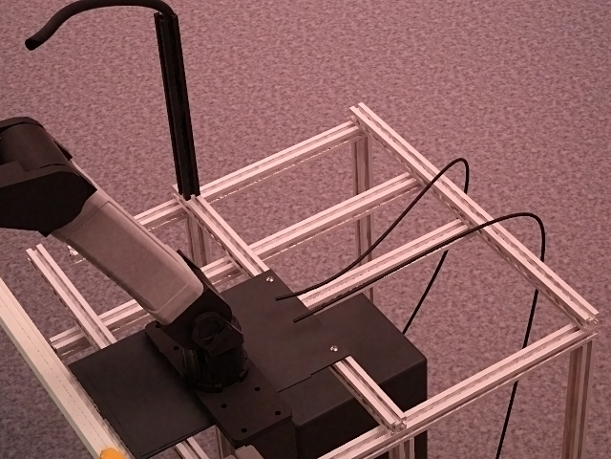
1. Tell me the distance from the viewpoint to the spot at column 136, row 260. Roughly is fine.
1.5 metres
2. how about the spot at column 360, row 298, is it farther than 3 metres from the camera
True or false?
False
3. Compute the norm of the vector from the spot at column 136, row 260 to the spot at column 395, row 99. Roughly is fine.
1.6 metres
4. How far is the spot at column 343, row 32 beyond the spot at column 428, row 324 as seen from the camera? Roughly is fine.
0.6 metres
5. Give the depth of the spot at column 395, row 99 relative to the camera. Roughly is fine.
3.1 metres
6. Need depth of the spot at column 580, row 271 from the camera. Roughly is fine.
2.7 metres
